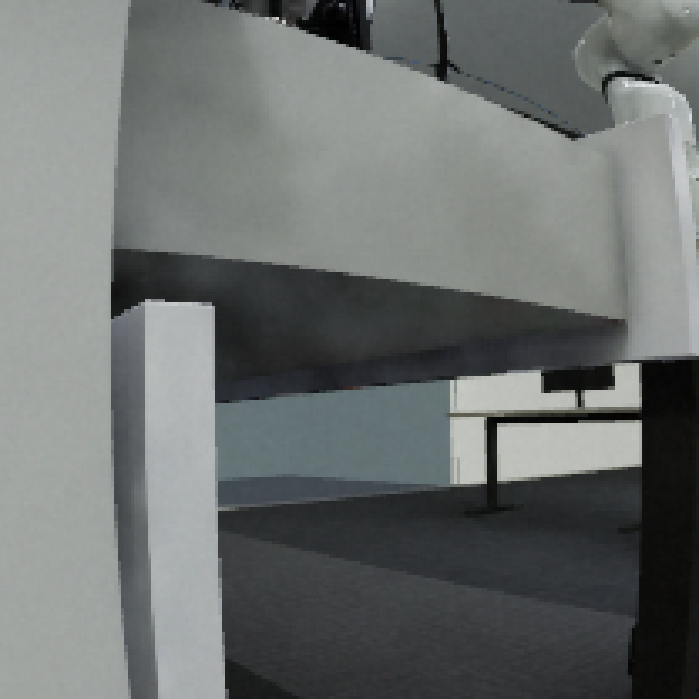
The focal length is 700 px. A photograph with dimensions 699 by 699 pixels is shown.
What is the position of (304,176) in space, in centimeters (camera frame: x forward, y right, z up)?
(24.1, -1.6, 6.1)

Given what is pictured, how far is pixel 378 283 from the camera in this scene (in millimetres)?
267

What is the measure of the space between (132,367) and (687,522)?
81.6 cm

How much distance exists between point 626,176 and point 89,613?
35.2 centimetres

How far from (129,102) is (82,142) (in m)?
0.05

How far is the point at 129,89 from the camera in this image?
0.20m

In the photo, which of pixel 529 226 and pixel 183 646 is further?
pixel 529 226

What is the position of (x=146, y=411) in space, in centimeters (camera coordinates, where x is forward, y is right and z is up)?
(15.9, -4.8, -1.4)

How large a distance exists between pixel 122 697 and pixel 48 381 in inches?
3.06

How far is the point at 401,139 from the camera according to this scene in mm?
272

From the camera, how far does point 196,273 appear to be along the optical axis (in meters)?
0.24

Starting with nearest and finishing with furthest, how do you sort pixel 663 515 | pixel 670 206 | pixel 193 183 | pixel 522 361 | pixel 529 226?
pixel 193 183 → pixel 529 226 → pixel 670 206 → pixel 522 361 → pixel 663 515

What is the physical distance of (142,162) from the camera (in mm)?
204

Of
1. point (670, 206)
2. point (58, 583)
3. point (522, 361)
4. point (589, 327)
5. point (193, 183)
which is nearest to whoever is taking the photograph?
point (58, 583)

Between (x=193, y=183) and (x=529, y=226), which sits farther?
(x=529, y=226)

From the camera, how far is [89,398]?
0.15m

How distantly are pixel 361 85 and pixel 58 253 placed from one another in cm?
15.5

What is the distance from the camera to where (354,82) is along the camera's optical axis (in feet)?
0.85

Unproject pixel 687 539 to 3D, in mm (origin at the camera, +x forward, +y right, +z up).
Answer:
(788, 432, -230)

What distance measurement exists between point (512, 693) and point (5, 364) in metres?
1.60

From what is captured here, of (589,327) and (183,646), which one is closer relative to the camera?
(183,646)

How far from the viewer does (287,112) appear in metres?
0.24

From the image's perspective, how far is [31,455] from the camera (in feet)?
0.47
